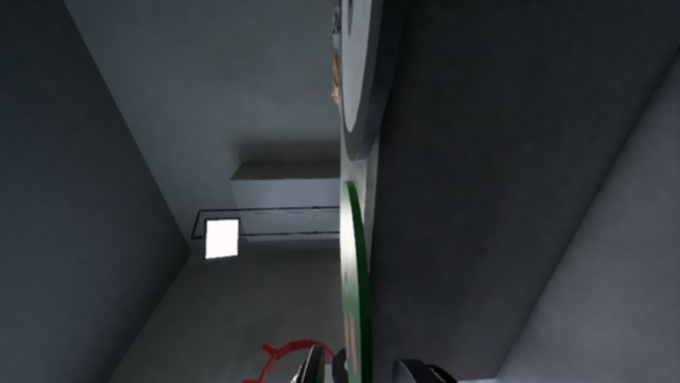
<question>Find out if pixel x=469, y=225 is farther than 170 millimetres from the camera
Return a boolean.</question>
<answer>false</answer>
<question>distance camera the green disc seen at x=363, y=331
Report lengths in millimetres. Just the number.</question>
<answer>73</answer>
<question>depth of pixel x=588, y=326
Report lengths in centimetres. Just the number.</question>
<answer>9.3</answer>
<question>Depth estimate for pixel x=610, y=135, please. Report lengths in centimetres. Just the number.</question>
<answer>7.8</answer>
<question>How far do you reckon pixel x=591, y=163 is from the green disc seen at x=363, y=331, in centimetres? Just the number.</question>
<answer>10.5</answer>
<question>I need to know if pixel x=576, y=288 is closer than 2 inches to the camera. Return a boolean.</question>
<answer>false</answer>
